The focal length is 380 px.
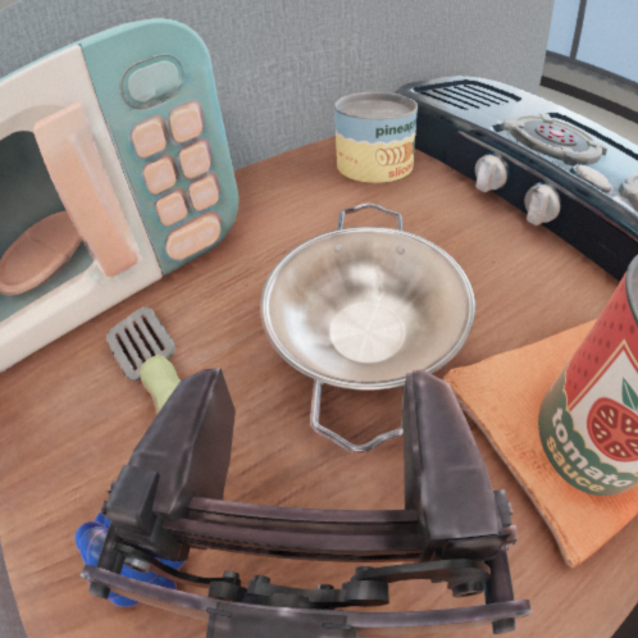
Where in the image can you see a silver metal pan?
[367,290]

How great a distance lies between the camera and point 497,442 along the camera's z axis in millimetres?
142

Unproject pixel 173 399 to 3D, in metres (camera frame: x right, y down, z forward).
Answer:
(-0.040, 0.022, 0.099)

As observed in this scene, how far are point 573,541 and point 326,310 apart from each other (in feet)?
0.530

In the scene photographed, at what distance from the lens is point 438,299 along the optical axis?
188mm

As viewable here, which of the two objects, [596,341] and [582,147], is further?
[582,147]

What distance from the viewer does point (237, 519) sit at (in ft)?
0.263

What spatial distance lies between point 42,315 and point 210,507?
190 millimetres

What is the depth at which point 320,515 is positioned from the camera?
78 millimetres

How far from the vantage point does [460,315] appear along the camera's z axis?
16.6 cm

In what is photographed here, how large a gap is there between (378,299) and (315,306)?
3.4cm

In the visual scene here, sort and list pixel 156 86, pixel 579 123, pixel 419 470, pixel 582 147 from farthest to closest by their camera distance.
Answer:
pixel 579 123 → pixel 582 147 → pixel 156 86 → pixel 419 470

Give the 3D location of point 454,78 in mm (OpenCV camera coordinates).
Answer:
(141, -263, 342)

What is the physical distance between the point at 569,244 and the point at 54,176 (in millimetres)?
306

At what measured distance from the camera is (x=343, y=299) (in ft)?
0.680

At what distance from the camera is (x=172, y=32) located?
0.466ft

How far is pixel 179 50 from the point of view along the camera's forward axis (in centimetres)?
15.1

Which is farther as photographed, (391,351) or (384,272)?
(384,272)
